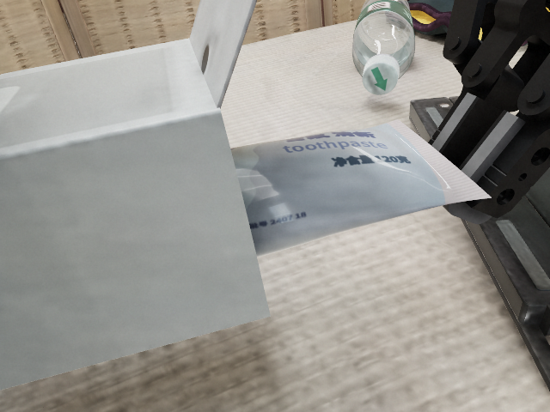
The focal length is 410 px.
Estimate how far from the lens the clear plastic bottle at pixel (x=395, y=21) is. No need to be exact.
39 cm.
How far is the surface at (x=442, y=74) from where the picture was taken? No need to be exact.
42 cm.
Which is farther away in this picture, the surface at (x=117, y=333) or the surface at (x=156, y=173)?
The surface at (x=117, y=333).
